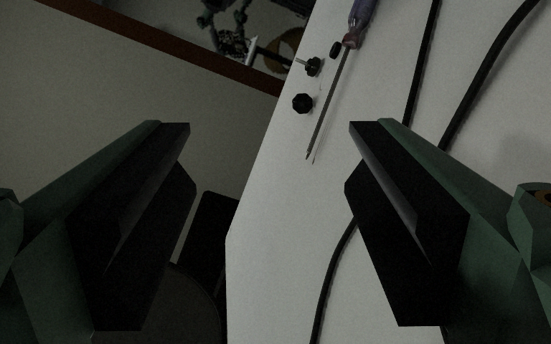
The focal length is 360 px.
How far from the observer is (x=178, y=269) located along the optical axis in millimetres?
1371

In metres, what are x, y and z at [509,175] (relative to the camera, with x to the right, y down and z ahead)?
(0.093, 0.001, 0.144)

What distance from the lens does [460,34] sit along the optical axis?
208 millimetres

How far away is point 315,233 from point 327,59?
0.26 meters

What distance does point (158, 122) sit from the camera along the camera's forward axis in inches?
3.74

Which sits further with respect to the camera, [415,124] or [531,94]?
[415,124]

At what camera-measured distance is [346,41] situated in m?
0.36

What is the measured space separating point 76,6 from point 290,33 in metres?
0.92

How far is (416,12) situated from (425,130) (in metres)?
0.12

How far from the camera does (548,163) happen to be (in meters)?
0.13

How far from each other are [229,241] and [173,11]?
1.25 m

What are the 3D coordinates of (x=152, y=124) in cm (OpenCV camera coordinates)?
(-3.1, -1.2, 9.2)

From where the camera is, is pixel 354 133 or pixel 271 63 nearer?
pixel 354 133

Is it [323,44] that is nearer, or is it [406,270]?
[406,270]

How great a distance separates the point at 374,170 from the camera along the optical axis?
7.3 centimetres

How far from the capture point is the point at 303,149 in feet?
1.45

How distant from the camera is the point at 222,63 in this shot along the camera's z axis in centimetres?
166.6
